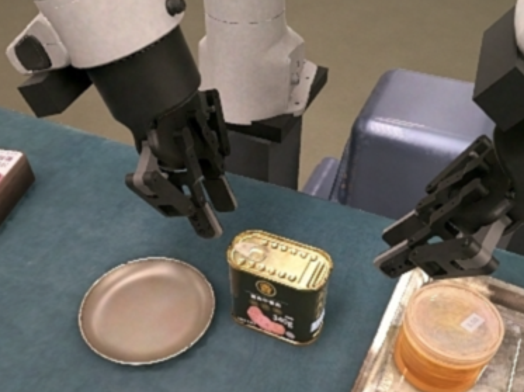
Based on this photo, what's the distance between the orange container at column 447, row 378 and the plate at column 152, row 301? Round it. Tell me briefly.
31 centimeters
For the plate at column 152, row 301, is its width over 21 centimeters? Return a boolean.
False
Before the grasp: does the can at column 280, row 299 fit within a 14 centimeters grip aperture? Return a boolean.
True
What's the depth of the plate at column 152, row 301 in this frame? Round it. Tell me briefly.
The plate at column 152, row 301 sits about 55 centimeters away.
What's the z-distance of the can at column 280, row 299 from the camera? Round it. Tell me briefly.
Estimated at 47 centimeters.
